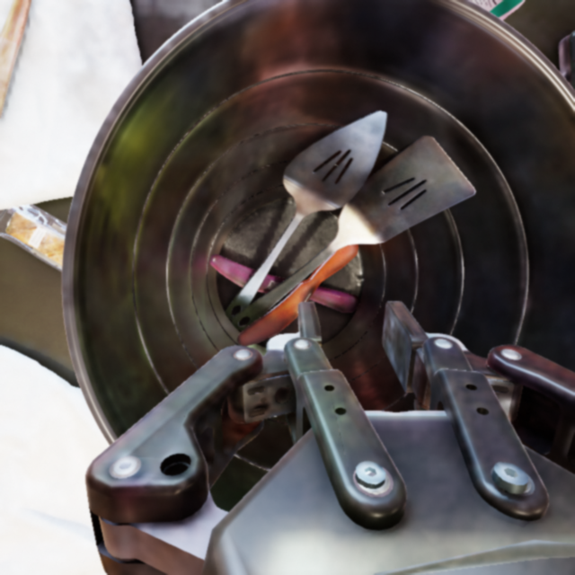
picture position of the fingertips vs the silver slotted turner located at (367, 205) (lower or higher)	lower
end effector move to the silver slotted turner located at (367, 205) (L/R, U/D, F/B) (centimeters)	4.5 right / 2.3 up / 18.4 forward
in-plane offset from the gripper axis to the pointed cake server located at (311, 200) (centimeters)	0.4 left / 2.5 up
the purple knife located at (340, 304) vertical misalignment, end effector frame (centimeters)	9.9 down
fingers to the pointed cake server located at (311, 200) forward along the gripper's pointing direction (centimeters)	19.5
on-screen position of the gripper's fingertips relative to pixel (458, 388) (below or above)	above
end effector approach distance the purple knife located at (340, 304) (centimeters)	25.2
